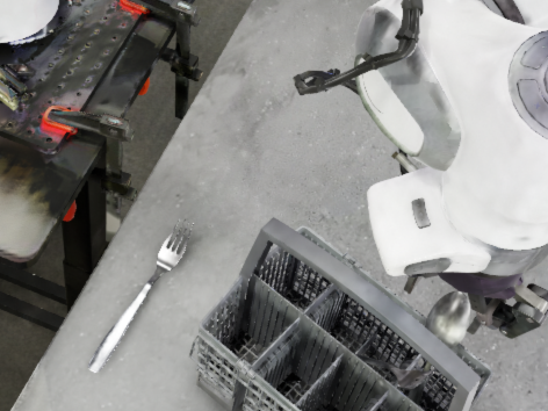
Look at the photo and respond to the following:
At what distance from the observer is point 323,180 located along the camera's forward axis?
110.4cm

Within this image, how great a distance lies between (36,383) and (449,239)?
45.9cm

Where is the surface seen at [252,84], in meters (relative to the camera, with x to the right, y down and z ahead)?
(-0.025, -0.143, 1.169)

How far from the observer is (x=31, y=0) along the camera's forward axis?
1166mm

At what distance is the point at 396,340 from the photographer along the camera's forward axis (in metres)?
0.931

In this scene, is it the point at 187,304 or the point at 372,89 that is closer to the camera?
the point at 372,89

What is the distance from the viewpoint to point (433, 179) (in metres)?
0.677

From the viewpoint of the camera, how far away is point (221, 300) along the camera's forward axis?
869 mm

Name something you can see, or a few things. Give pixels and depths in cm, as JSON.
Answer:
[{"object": "gray basket", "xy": [317, 362], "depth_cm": 90.9}, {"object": "silver fork", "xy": [166, 257], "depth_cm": 101.8}]

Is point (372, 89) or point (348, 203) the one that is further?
point (348, 203)

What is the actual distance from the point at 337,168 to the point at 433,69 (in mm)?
527

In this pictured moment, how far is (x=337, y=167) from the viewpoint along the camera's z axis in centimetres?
111.6

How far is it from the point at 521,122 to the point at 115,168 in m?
0.744

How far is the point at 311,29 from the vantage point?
123.0cm

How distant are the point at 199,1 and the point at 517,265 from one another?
2.015 metres

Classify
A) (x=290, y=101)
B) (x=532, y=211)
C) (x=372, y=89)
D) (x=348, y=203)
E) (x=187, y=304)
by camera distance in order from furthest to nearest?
(x=290, y=101)
(x=348, y=203)
(x=187, y=304)
(x=372, y=89)
(x=532, y=211)

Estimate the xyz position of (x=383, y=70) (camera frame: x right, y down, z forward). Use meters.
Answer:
(0.066, -0.081, 0.603)

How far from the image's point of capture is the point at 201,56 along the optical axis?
8.086ft
